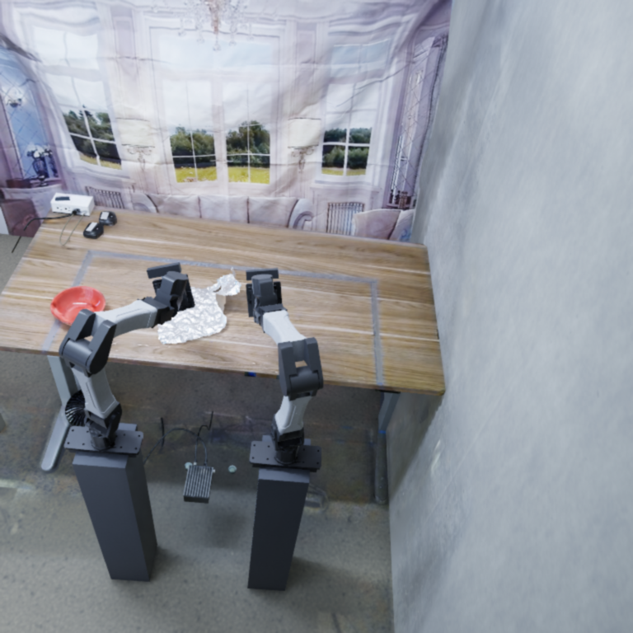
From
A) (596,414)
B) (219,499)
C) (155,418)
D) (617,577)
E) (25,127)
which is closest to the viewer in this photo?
(617,577)

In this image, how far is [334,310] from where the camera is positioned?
214.6 cm

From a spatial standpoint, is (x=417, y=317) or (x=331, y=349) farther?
(x=417, y=317)

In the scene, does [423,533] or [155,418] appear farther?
[155,418]

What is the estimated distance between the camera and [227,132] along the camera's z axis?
2090 millimetres

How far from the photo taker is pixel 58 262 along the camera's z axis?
2.146 meters

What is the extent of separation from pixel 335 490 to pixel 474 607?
1.132 metres

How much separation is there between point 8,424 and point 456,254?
1998 mm

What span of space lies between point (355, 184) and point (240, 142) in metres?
0.465

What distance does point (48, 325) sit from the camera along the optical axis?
194.7 centimetres

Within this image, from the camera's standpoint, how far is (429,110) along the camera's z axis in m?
2.098

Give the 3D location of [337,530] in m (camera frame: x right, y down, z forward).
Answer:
(0.085, 0.866, 2.472)

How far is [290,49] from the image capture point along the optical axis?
1.890m

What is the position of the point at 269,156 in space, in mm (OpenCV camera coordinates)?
(-171, -578, 2204)

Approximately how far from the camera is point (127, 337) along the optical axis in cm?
195.3

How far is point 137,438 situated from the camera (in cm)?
168.8

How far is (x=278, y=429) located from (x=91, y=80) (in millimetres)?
1252
